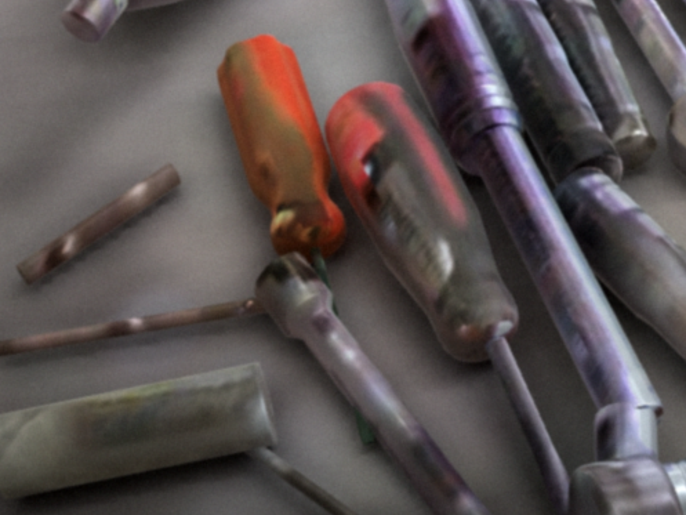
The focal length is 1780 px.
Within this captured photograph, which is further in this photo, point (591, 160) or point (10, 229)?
point (10, 229)

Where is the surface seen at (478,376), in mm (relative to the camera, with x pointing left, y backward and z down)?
(-37, -488, 33)

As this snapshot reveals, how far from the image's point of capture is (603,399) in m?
0.45

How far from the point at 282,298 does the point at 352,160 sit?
0.144 feet

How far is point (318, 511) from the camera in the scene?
1.550 ft

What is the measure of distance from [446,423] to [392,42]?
13.6 centimetres

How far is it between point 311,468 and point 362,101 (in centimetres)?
10.5

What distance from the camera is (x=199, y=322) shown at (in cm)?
50.3

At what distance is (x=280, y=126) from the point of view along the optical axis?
1.691 ft

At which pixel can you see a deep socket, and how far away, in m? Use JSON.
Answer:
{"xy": [665, 289], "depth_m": 0.470}

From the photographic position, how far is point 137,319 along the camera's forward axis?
50.3 centimetres

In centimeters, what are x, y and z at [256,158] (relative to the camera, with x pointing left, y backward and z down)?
(2.5, -51.4, -2.9)

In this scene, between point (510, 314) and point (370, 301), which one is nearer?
point (510, 314)

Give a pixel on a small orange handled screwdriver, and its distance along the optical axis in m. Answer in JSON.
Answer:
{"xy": [262, 135], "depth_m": 0.514}

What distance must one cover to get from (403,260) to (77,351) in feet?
0.33

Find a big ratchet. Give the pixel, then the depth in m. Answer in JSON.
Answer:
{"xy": [616, 499], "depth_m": 0.418}

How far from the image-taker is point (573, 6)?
0.53 meters

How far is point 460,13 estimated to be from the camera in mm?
523

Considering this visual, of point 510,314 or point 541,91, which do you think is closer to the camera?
point 510,314

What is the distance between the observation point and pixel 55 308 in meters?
0.52
